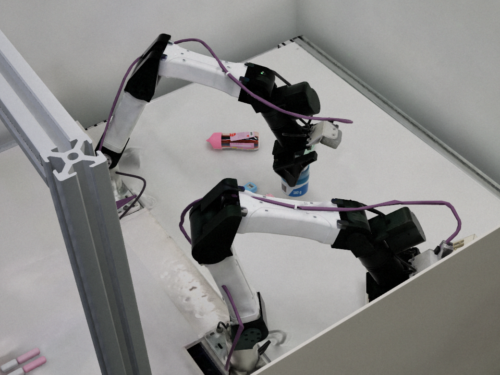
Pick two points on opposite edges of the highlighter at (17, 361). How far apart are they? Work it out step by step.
Real span ≈ 8.4 cm
Endpoints: (1, 370), (39, 350)
Apparent span = sqrt((39 - 1)^2 + (370 - 350)^2) = 43 px
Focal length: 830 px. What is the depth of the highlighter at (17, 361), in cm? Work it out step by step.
Distance from the camera = focal length * real span / apparent span = 830 * 8.4 / 43 = 162.1 cm
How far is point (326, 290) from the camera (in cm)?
183.1
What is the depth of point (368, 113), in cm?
227.1
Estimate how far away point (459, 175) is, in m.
2.072
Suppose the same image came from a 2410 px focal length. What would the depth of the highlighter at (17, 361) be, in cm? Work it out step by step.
Distance from the camera = focal length * real span / apparent span = 2410 * 8.4 / 43 = 470.8 cm
